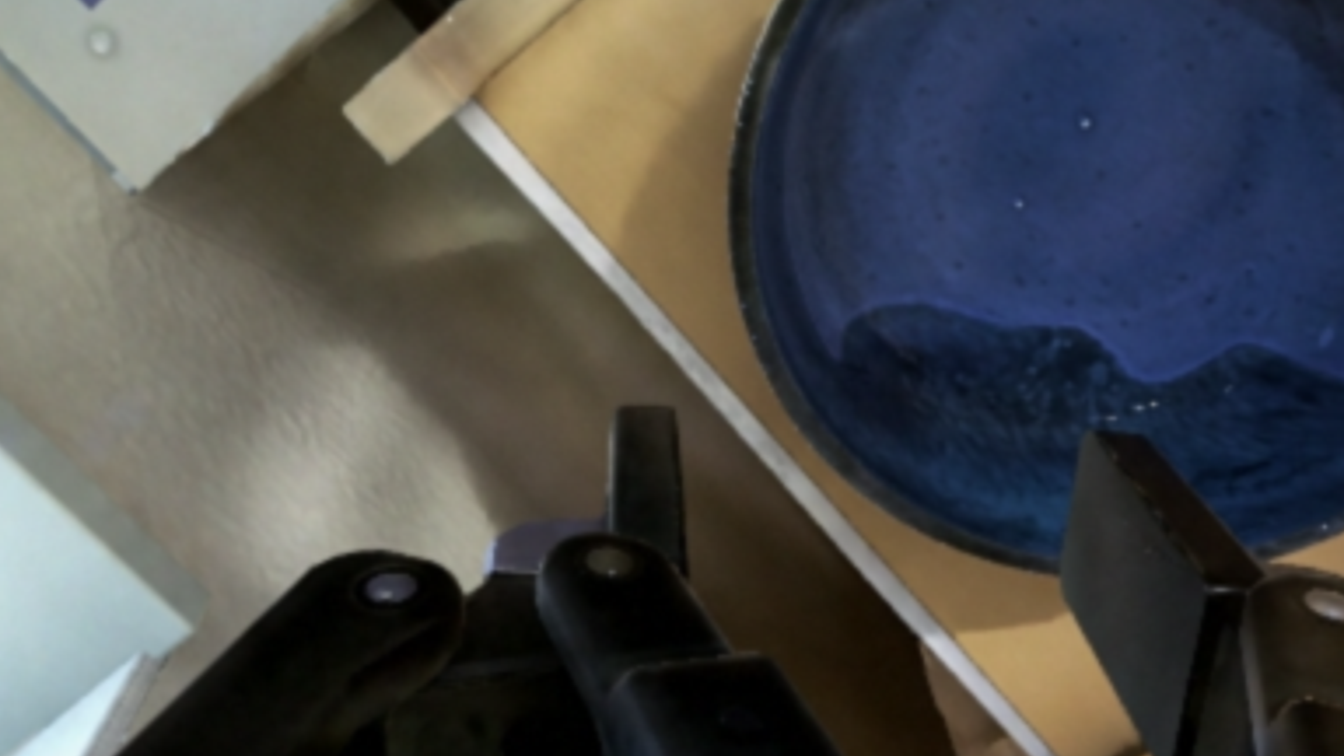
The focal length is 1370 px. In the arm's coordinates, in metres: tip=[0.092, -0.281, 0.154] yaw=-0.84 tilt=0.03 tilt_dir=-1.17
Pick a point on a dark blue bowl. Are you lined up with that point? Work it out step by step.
Dark blue bowl: at (1331, 61)
Spot straight below the gripper: (752, 199)
Gap right in the image ≈ 0.140 m
Gap up in the image ≈ 0.026 m
Image right, in the arm's axes = (cos(yaw), sin(yaw)) = (cos(-0.84), sin(-0.84)) = (0.667, -0.745)
Image up, in the arm's axes = (-sin(yaw), cos(yaw)) = (0.745, 0.667)
Move = gap right · image right + gap up · image up = 0.140 · (0.667, -0.745) + 0.026 · (0.745, 0.667) = (0.113, -0.087) m
Goal = tip + move = (0.092, -0.281) + (0.113, -0.087) = (0.205, -0.368) m
Length of the move = √(0.113² + (-0.087)²) = 0.143 m
Lined up (within 0.02 m)? 0.143 ≥ 0.02, so no
